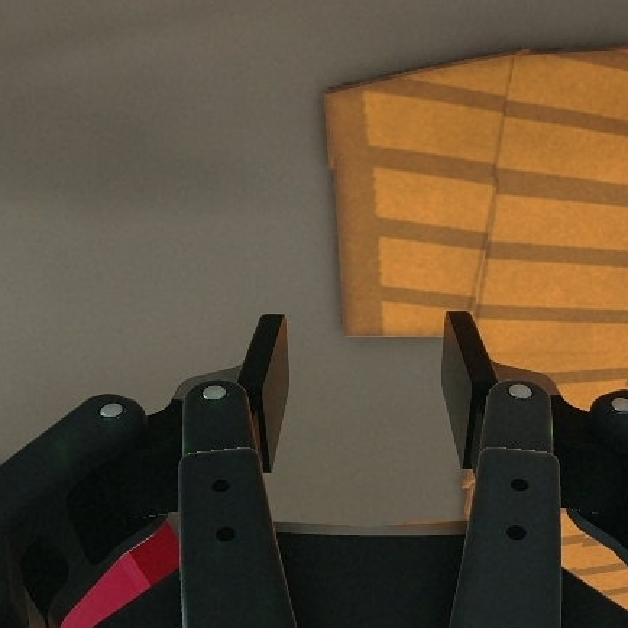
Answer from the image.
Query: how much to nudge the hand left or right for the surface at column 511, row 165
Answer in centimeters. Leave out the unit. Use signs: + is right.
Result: 5.6
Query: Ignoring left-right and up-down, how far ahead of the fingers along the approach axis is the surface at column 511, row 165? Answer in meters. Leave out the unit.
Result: 0.077
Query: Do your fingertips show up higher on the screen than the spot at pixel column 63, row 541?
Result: yes
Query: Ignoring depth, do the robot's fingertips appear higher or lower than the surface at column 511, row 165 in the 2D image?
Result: lower
